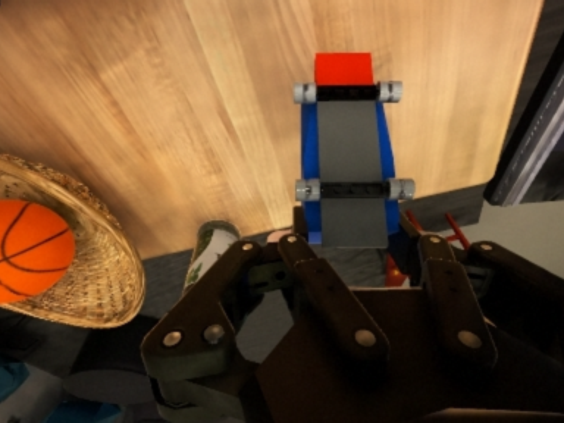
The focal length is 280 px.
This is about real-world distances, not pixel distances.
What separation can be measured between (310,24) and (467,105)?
0.484 feet

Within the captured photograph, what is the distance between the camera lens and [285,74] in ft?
0.683

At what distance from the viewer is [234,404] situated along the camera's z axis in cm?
6.8

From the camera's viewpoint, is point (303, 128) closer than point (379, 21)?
Yes

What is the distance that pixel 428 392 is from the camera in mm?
60

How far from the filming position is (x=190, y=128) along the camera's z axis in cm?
23.4

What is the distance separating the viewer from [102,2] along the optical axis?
17.8 centimetres

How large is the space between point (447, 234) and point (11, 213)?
204.4 centimetres

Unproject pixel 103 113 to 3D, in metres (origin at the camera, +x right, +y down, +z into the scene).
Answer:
(-0.141, -0.078, 0.223)

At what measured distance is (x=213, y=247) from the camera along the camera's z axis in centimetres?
27.0

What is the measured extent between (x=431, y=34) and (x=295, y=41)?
0.317 ft

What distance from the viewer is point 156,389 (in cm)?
7.7

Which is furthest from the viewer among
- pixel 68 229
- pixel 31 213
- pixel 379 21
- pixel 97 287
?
pixel 97 287

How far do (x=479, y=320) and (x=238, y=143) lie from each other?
214 millimetres

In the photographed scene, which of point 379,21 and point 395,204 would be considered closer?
point 395,204

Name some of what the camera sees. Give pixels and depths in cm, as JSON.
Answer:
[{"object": "blue toy", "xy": [353, 156], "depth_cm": 14.3}]

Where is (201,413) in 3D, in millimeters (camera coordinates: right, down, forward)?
(-22, 56, 77)

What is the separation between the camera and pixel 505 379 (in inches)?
2.44
